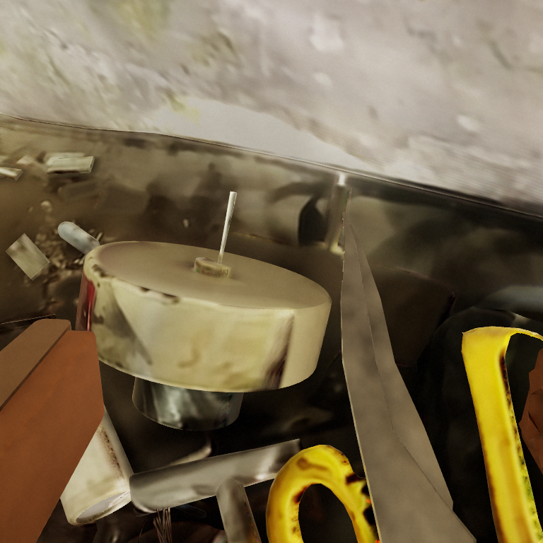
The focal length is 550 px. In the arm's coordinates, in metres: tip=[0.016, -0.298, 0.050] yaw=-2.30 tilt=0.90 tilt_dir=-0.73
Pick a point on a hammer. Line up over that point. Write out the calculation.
Hammer: at (242, 527)
Spot straight below the gripper: (293, 514)
Offset right in the picture ≈ -0.017 m
Offset up in the picture ≈ -0.005 m
Picture right, in the arm's axes = (cos(yaw), sin(yaw)) = (cos(-2.30), sin(-2.30)) = (-0.666, -0.746)
Picture up, in the arm's axes = (-sin(yaw), cos(yaw)) = (0.746, -0.666)
Move = offset right × picture right + offset up × picture up = -0.017 × (-0.666, -0.746) + (-0.005) × (0.746, -0.666) = (0.008, 0.016) m
Goal = tip + move = (0.016, -0.298) + (0.008, 0.016) = (0.024, -0.282) m
Distance to move = √(0.008² + 0.016²) = 0.018 m
Lined up before moving (within 0.02 m)? 0.018 < 0.02, so yes
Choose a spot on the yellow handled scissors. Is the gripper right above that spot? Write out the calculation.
Yellow handled scissors: at (413, 505)
Spot straight below the gripper: (293, 514)
Offset right in the picture ≈ 0.038 m
Offset up in the picture ≈ 0.004 m
Picture right, in the arm's axes = (cos(yaw), sin(yaw)) = (cos(-2.30), sin(-2.30)) = (-0.666, -0.746)
Picture up, in the arm's axes = (-sin(yaw), cos(yaw)) = (0.746, -0.666)
Move = offset right × picture right + offset up × picture up = 0.038 × (-0.666, -0.746) + 0.004 × (0.746, -0.666) = (-0.022, -0.031) m
Goal = tip + move = (0.016, -0.298) + (-0.022, -0.031) = (-0.006, -0.329) m
Distance to move = √((-0.022)² + (-0.031)²) = 0.038 m
Lined up (within 0.02 m)? 0.038 ≥ 0.02, so no
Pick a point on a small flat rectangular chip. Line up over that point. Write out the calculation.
Small flat rectangular chip: at (30, 255)
Spot straight below the gripper: (293, 514)
Offset right in the picture ≈ -0.147 m
Offset up in the picture ≈ 0.127 m
Picture right, in the arm's axes = (cos(yaw), sin(yaw)) = (cos(-2.30), sin(-2.30)) = (-0.666, -0.746)
Picture up, in the arm's axes = (-sin(yaw), cos(yaw)) = (0.746, -0.666)
Move = offset right × picture right + offset up × picture up = -0.147 × (-0.666, -0.746) + 0.127 × (0.746, -0.666) = (0.193, 0.025) m
Goal = tip + move = (0.016, -0.298) + (0.193, 0.025) = (0.209, -0.273) m
Distance to move = √(0.193² + 0.025²) = 0.195 m
Lined up before moving (within 0.02 m)? 0.195 ≥ 0.02, so no
